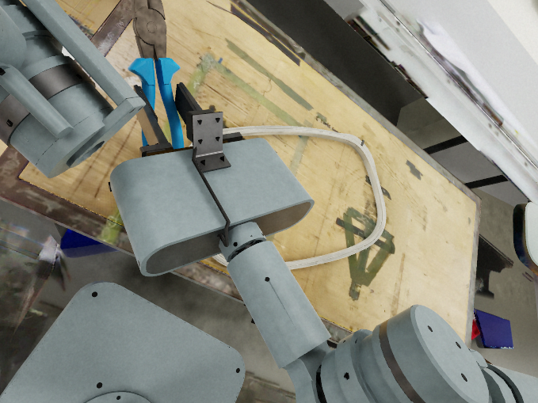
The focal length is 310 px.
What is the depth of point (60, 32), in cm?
18.2
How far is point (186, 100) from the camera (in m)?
0.323
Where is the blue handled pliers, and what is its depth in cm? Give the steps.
Location: (152, 34)
Edge pixels: (130, 71), (172, 59)
Apparent size = √((172 − 130)² + (71 − 59)²) = 44 px
True size ≈ 4.5 cm
Distance from the camera = focal length × true size / apparent size = 310 × 4.5 / 44 = 31.7 cm
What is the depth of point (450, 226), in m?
0.678
